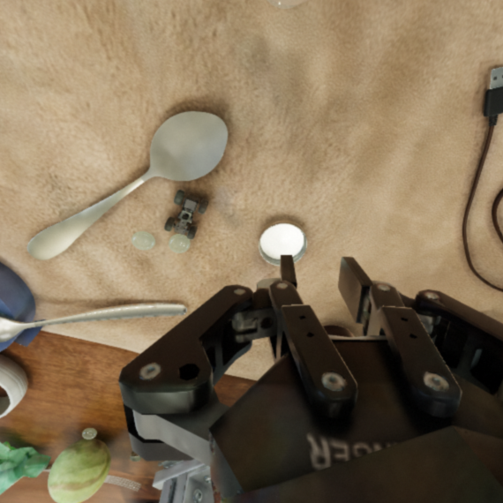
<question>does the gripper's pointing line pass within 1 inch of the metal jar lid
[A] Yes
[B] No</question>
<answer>A</answer>
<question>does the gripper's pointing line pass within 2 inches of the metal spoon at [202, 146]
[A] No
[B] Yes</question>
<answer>A</answer>
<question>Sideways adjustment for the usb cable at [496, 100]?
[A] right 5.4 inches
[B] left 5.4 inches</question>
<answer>A</answer>
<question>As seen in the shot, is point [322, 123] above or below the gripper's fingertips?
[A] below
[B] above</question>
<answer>B</answer>
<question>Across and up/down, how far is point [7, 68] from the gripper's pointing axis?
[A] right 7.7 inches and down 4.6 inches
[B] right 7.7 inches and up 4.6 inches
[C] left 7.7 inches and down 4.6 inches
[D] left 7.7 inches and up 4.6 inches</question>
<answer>D</answer>
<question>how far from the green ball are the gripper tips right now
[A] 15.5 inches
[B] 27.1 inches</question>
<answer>A</answer>
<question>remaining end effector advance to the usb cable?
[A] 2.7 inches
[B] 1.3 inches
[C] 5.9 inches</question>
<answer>A</answer>
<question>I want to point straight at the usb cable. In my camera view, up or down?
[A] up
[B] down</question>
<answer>A</answer>
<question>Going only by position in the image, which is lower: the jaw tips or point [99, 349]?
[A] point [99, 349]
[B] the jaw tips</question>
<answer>A</answer>
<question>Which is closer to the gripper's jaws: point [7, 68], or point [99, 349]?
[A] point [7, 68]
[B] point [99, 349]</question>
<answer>A</answer>
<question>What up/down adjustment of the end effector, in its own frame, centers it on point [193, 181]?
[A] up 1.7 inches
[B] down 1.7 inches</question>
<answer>A</answer>
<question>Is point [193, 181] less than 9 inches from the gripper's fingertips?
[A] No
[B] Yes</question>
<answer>B</answer>
